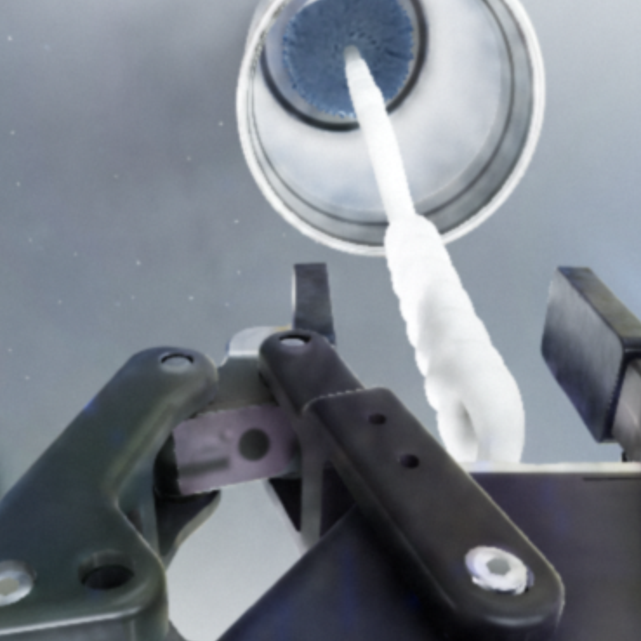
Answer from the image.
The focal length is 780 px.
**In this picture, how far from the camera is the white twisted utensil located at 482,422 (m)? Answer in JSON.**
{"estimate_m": 0.129}

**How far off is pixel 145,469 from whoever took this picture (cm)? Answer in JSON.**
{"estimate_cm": 10.1}

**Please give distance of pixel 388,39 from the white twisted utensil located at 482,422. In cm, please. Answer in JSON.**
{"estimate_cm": 25.7}

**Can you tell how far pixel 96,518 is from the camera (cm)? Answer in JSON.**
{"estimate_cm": 8.5}

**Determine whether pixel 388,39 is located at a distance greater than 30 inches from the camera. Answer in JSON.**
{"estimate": false}

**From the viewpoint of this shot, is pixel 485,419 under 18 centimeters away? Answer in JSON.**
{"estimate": true}

